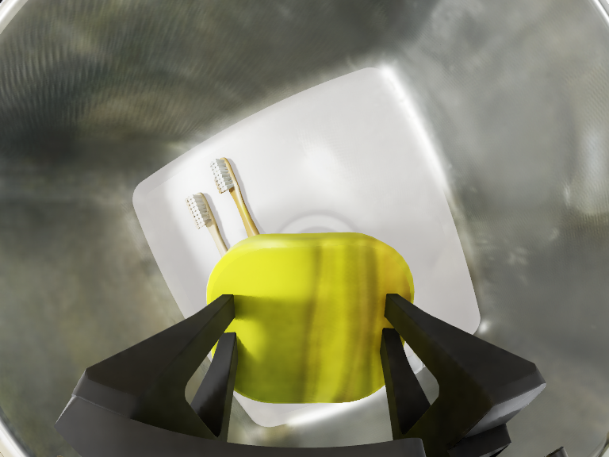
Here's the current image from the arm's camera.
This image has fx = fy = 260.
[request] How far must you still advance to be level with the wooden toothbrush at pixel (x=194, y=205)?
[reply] Around 9.9 cm.
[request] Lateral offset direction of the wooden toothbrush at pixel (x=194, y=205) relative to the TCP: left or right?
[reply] Left.
